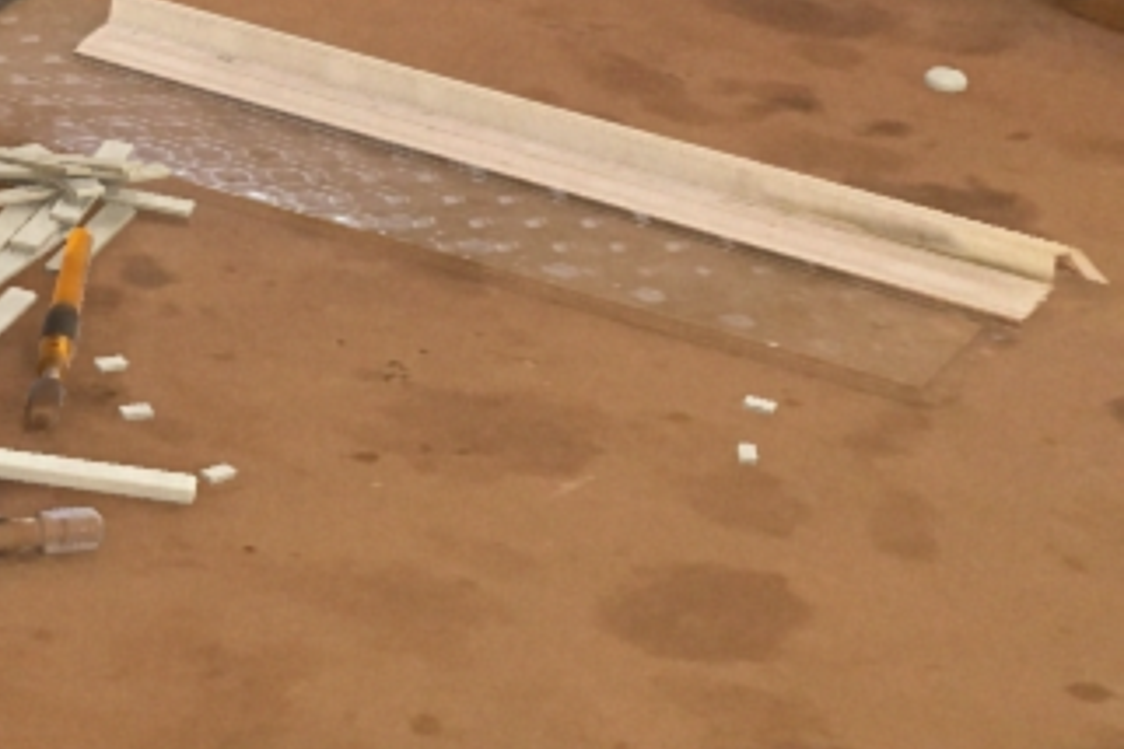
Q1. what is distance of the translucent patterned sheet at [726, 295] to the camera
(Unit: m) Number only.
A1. 1.76

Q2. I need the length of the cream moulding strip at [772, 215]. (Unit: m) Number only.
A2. 0.45

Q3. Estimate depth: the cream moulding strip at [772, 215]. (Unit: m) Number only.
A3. 1.83

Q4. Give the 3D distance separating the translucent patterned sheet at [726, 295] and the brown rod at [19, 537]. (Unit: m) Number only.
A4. 0.39

